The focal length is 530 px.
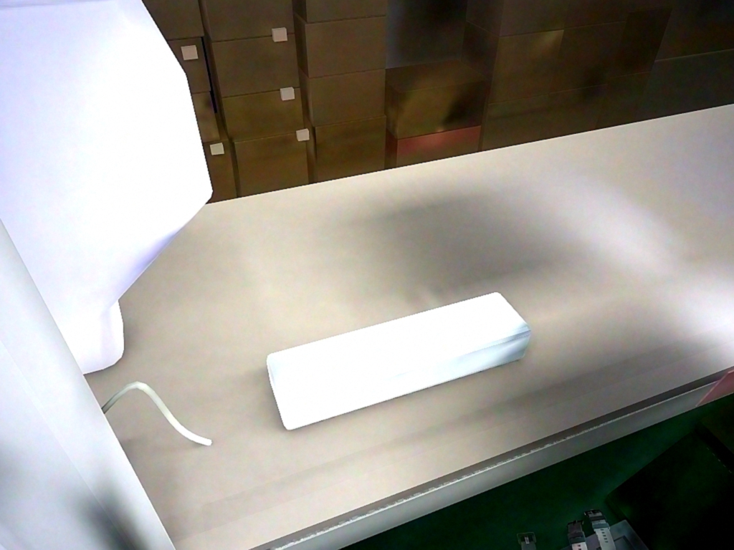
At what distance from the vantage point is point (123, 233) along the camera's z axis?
44.1 cm

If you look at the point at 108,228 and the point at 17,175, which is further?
the point at 108,228

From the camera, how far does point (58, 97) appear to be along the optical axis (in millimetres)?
368

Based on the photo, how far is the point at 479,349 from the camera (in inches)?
18.79

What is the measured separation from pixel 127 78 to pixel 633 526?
983 millimetres

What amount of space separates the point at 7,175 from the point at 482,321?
1.328 feet

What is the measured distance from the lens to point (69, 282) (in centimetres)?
44.7

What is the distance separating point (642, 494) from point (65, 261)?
96.7 centimetres

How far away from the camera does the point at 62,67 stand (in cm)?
35.9

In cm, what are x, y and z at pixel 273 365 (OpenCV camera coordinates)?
(-8.1, 7.9, 45.8)

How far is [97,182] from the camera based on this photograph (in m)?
0.410

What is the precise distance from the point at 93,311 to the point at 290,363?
0.184 m

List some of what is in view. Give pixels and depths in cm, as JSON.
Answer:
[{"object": "long white block", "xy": [322, 368], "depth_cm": 45.5}]

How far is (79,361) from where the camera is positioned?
493 mm

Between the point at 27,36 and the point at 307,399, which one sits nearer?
the point at 27,36

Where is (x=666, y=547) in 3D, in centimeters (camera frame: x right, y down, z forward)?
(48.9, 44.4, 85.8)

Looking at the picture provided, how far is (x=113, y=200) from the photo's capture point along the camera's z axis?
1.386 ft

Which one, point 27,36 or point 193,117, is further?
point 193,117
